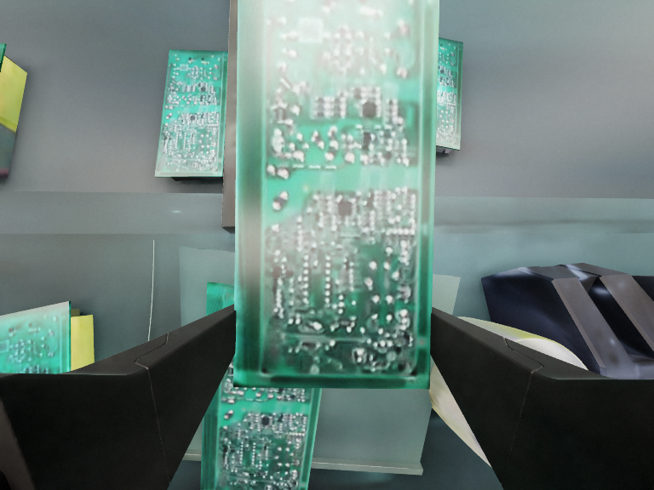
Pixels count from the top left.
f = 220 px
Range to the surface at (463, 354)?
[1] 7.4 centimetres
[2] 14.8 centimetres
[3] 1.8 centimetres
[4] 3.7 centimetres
[1] 7.4 centimetres
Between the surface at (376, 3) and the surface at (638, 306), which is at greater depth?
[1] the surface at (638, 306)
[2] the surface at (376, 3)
[1] the surface at (638, 306)
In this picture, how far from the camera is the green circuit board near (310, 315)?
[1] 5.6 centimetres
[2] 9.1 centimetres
[2] 9.1 centimetres
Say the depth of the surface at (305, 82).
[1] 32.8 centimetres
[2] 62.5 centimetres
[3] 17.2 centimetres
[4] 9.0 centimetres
[4] 9.0 centimetres
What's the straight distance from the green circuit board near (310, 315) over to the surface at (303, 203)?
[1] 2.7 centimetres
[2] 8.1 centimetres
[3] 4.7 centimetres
[3] 4.7 centimetres
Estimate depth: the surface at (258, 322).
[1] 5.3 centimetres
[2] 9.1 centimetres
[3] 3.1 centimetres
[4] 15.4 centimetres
[2] 9.1 centimetres
